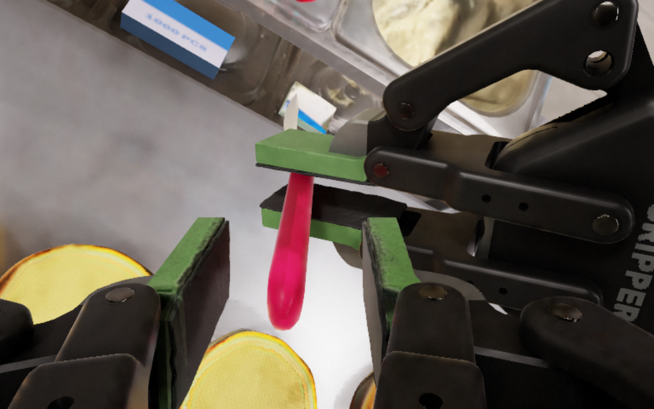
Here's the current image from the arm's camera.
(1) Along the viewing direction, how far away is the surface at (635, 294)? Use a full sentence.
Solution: Seen from the camera, the surface at (635, 294) lies at a depth of 11.8 cm.
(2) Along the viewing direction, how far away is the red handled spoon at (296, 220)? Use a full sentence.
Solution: Seen from the camera, the red handled spoon at (296, 220) lies at a depth of 12.3 cm.
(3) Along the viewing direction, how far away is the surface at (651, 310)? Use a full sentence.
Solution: Seen from the camera, the surface at (651, 310) lies at a depth of 11.9 cm.
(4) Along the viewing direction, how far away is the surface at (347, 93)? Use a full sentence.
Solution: Seen from the camera, the surface at (347, 93) lies at a depth of 47.7 cm.
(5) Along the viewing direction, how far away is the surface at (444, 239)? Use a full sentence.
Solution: Seen from the camera, the surface at (444, 239) lies at a depth of 14.1 cm.
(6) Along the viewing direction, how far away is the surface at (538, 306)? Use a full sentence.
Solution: Seen from the camera, the surface at (538, 306) lies at a depth of 7.1 cm.
